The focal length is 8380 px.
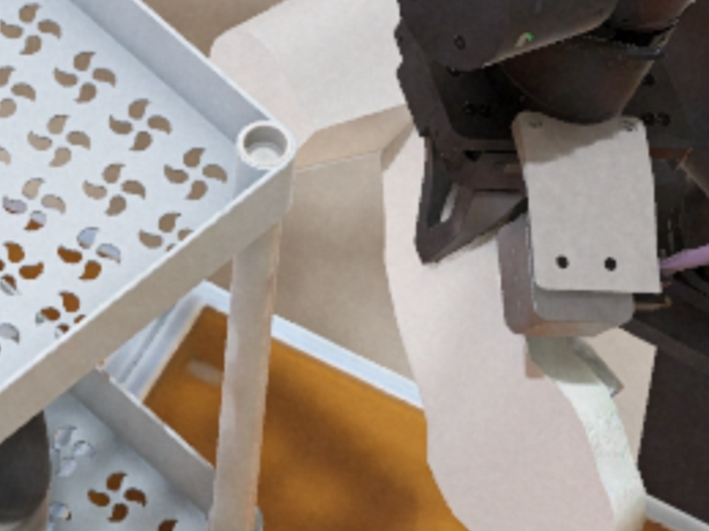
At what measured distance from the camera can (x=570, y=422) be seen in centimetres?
304.2

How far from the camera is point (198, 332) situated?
326.9 centimetres

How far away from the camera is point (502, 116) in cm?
301.8

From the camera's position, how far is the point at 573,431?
3.04m

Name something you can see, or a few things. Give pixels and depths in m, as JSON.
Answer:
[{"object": "perforated tray", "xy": [173, 75], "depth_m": 2.965}]

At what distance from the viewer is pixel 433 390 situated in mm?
3105

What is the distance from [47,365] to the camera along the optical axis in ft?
9.44

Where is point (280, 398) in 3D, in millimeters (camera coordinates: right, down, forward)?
(-29, 52, 3255)

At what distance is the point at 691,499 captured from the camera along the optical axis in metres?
3.40

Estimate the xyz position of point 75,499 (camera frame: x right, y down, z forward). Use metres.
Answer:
(-0.106, 0.089, 3.173)

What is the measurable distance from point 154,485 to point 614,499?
21.6 cm

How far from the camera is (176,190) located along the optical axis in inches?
116.13
